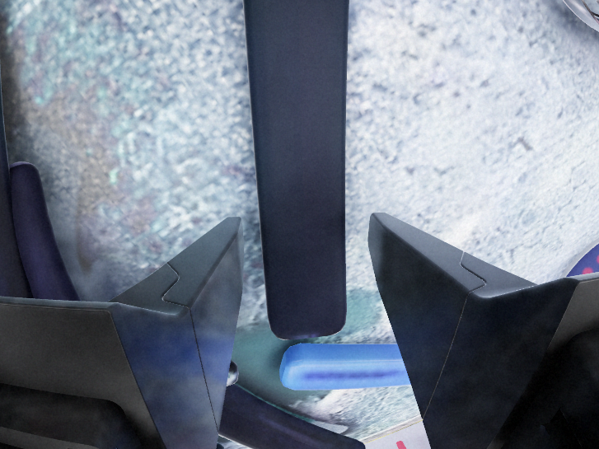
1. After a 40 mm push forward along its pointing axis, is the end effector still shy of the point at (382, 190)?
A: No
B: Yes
A
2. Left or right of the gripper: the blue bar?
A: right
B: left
A
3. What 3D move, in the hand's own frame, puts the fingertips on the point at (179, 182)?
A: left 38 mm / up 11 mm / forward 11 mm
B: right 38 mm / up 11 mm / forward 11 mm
A
